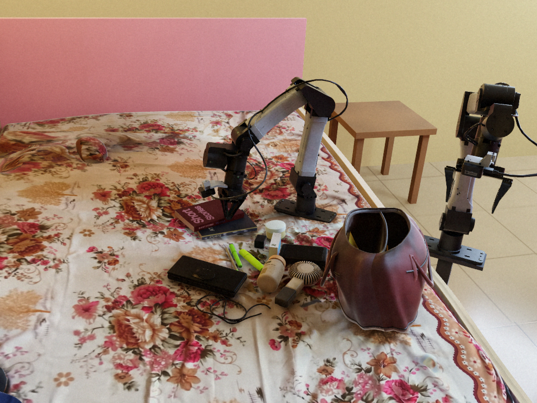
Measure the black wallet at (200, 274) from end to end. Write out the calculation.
Physical size ≈ 19.4 cm
Edge pixels: (172, 266), (241, 286)
Size in the image = √((241 − 172)² + (286 − 266)²) = 72 px
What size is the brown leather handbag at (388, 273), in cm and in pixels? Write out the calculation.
Physical size ≈ 23.6 cm
Edge pixels: (331, 242), (422, 291)
Size in the image = √((422 − 331)² + (291 − 242)²) = 103 px
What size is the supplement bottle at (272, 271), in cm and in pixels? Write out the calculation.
Physical size ≈ 9.9 cm
Edge pixels: (263, 291), (279, 259)
Size in the image = √((279 − 263)² + (291 − 259)²) = 36 px
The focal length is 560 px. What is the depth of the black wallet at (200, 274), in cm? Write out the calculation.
Distance from the camera = focal length × physical size / size in the image = 560 × 19.4 / 72 = 150.9 cm
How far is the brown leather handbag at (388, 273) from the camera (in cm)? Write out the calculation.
Distance from the camera = focal length × physical size / size in the image = 560 × 23.6 / 103 = 128.3 cm
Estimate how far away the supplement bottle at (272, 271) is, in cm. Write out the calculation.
Distance from the camera = focal length × physical size / size in the image = 560 × 9.9 / 36 = 154.0 cm
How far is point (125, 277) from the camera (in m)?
1.445
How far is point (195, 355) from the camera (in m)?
1.230
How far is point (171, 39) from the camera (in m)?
2.442
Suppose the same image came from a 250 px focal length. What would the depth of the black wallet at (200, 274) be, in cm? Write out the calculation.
Distance from the camera = focal length × physical size / size in the image = 250 × 19.4 / 72 = 67.4 cm
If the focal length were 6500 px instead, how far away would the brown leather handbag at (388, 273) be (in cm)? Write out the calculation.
Distance from the camera = focal length × physical size / size in the image = 6500 × 23.6 / 103 = 1489.3 cm
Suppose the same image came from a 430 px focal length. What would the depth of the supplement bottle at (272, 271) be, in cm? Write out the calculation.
Distance from the camera = focal length × physical size / size in the image = 430 × 9.9 / 36 = 118.2 cm
